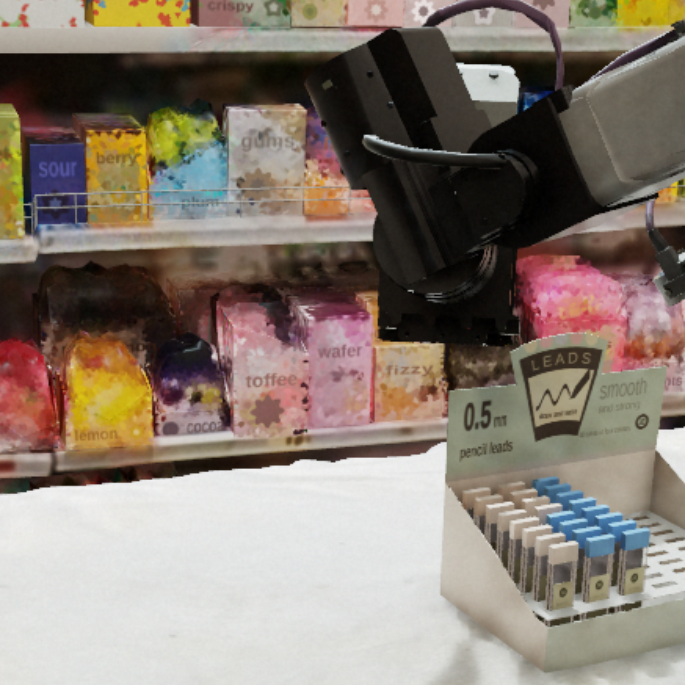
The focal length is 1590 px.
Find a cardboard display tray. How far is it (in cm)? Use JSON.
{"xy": [621, 428], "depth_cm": 106.6}
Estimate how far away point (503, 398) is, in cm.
100.8
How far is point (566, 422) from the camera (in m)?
1.040
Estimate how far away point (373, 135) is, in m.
0.778
